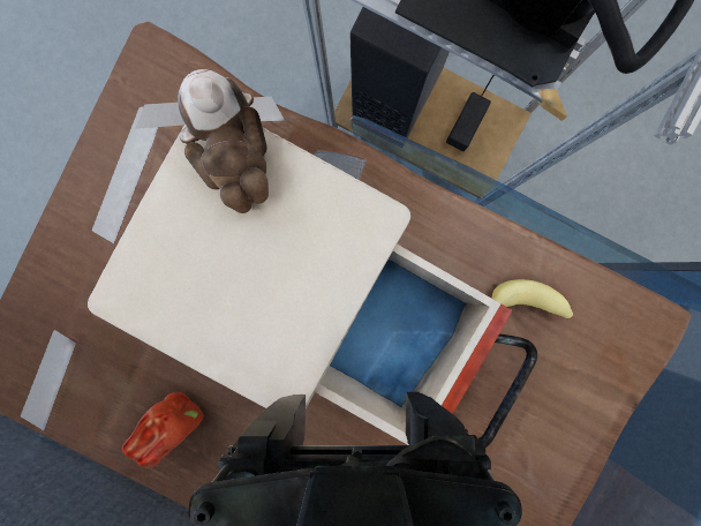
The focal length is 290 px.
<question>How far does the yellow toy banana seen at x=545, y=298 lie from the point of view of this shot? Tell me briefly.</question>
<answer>About 25.2 cm.</answer>
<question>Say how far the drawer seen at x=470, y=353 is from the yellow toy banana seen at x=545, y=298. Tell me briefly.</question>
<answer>Around 11.7 cm, point to point.</answer>
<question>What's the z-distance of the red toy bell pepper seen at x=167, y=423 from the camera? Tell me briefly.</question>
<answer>Around 23.7 cm.</answer>
